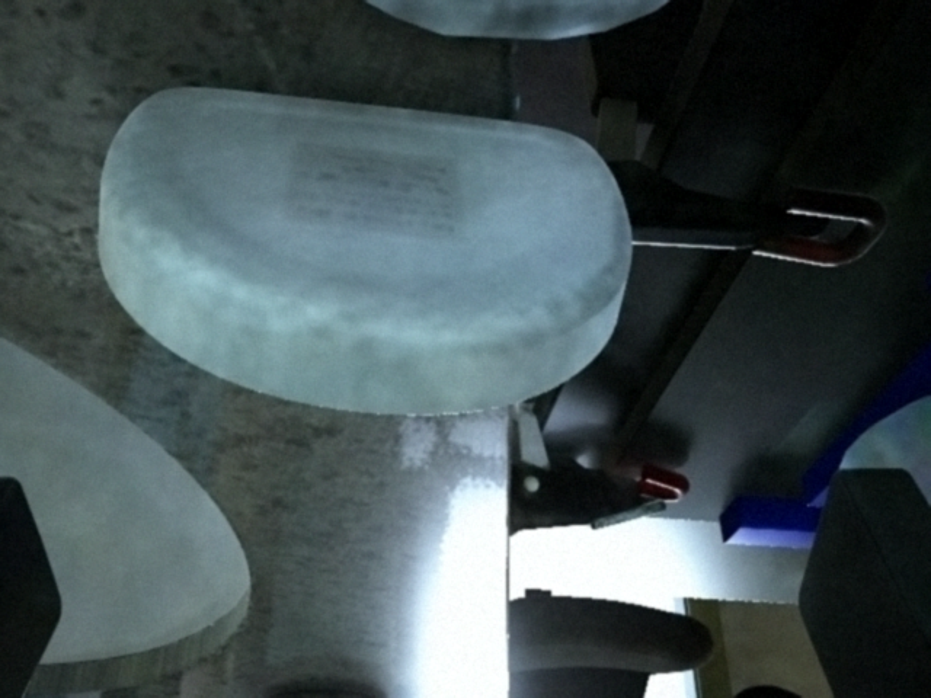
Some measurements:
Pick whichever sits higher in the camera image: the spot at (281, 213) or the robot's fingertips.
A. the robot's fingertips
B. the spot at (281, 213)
B.
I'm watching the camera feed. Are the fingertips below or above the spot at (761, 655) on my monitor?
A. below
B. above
B.
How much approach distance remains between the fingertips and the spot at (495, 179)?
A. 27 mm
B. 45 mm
B.
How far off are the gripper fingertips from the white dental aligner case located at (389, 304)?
20 mm
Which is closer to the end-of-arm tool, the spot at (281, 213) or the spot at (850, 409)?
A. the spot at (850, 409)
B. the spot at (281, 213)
B.
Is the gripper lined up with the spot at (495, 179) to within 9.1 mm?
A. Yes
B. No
B.
